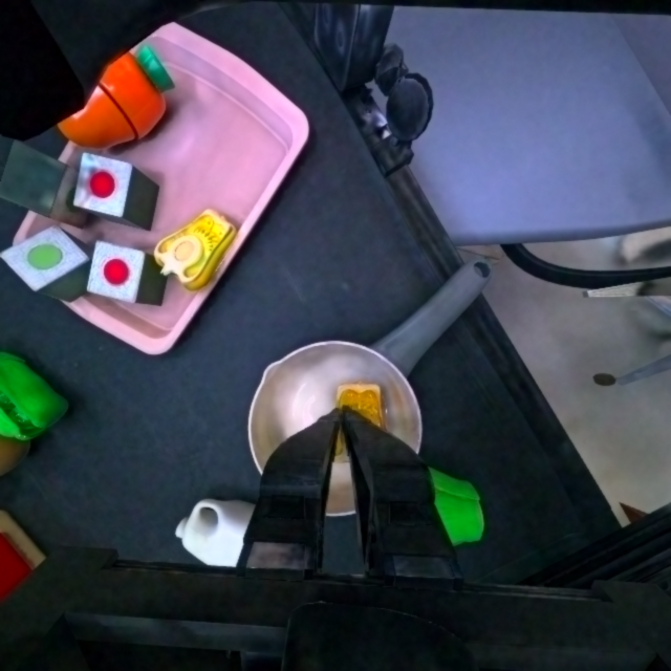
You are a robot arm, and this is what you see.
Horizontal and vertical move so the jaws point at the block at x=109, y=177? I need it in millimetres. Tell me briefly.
Correction is 163 mm left and 159 mm up.
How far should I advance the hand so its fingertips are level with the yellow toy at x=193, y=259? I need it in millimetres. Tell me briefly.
23 mm ahead.
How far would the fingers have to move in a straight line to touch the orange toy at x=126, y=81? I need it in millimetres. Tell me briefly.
Around 260 mm to the orange toy at x=126, y=81.
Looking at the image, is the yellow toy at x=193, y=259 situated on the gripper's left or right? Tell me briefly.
The answer is left.
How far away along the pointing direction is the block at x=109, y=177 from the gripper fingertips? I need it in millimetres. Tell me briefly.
That'd be 36 mm.
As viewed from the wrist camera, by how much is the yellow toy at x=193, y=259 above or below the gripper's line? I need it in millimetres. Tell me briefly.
It's 104 mm up.
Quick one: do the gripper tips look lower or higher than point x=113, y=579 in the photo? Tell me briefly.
The gripper tips are higher in the photo.
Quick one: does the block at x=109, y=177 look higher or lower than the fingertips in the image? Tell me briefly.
The block at x=109, y=177 is higher in the image.
